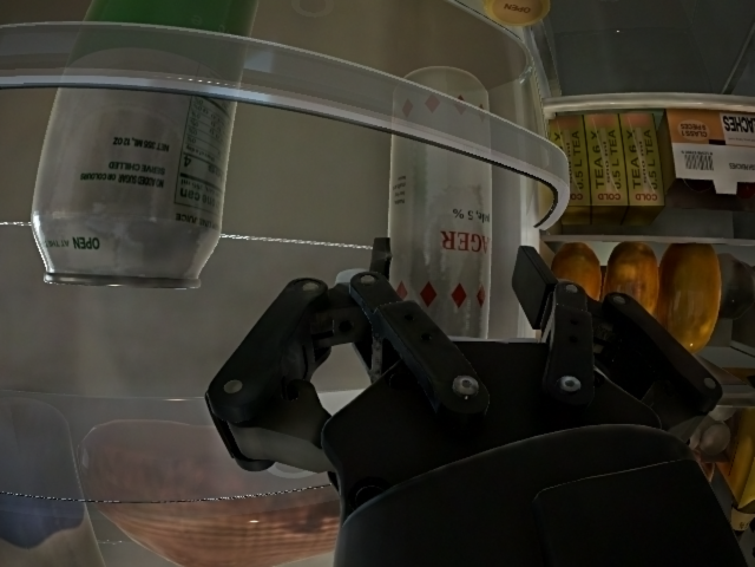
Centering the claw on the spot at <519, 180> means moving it 1.6 in right and 1.2 in up.
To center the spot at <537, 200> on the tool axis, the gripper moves 2.0 in right and 0.8 in up.
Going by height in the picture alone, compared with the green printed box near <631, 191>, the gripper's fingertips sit lower.
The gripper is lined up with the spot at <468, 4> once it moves 1.0 in right and 5.6 in up.
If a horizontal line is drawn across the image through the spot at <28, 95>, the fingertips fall below it.
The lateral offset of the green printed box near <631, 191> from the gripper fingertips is 11.4 in right.
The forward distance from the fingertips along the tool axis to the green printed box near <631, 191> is 10.4 in.
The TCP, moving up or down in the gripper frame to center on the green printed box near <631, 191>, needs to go 0.8 in down.
